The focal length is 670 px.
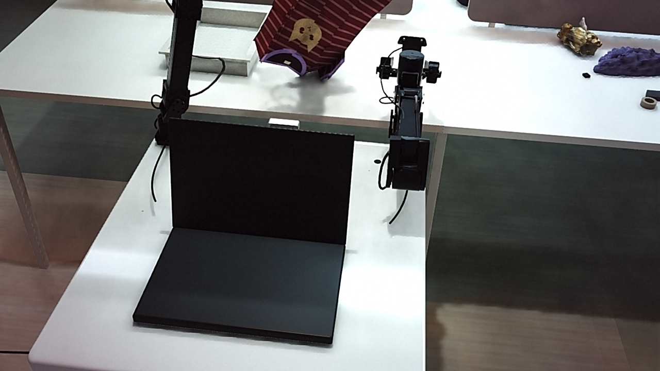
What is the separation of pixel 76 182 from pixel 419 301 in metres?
1.938

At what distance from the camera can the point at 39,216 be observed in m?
2.617

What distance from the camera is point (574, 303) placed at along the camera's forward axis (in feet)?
7.716

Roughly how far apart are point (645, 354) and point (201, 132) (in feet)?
5.495

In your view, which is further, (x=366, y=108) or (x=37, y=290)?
(x=37, y=290)

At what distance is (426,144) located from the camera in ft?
4.596

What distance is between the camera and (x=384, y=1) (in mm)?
1868

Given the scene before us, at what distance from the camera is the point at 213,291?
4.276 ft

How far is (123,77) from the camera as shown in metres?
2.007

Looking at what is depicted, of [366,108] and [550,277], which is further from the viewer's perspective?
[550,277]

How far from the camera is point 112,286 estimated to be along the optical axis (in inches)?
52.44

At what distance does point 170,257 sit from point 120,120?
1.988m

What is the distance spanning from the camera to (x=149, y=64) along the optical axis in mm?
2080

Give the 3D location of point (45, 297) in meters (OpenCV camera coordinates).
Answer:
(-0.979, 0.383, 2.289)

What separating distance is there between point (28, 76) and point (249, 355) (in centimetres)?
125.8

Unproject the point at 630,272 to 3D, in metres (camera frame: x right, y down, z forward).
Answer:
(1.120, 0.324, 2.485)
